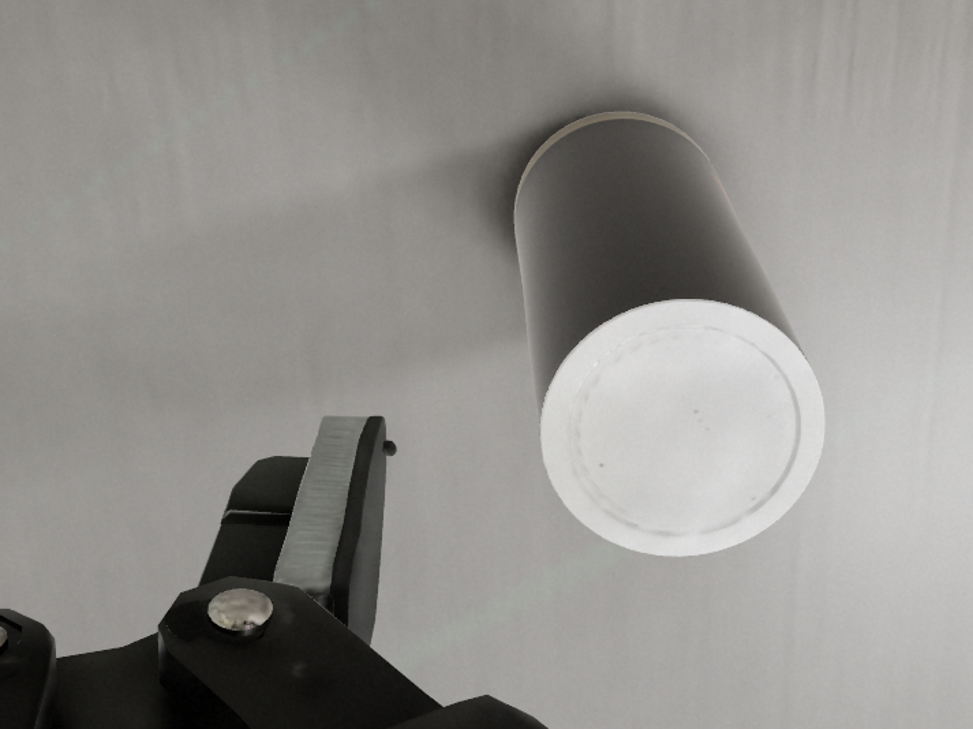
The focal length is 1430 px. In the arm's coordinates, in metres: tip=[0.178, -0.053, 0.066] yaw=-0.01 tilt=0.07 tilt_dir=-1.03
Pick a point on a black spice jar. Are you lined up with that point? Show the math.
Black spice jar: pixel (601, 199)
Where the gripper would land: (707, 333)
Gap right in the picture ≈ -0.011 m
Gap up in the picture ≈ 0.003 m
Picture right, in the arm's axes = (cos(yaw), sin(yaw)) = (cos(-0.01), sin(-0.01)) = (1.000, -0.010)
Picture up, in the arm's axes = (-sin(yaw), cos(yaw)) = (0.010, 1.000)
Move = gap right × picture right + gap up × picture up = -0.011 × (1.000, -0.010) + 0.003 × (0.010, 1.000) = (-0.011, 0.003) m
Goal = tip + move = (0.178, -0.053) + (-0.011, 0.003) = (0.167, -0.050) m
Length of the move = √((-0.011)² + 0.003²) = 0.011 m
Lined up (within 0.02 m)? 0.011 < 0.02, so yes
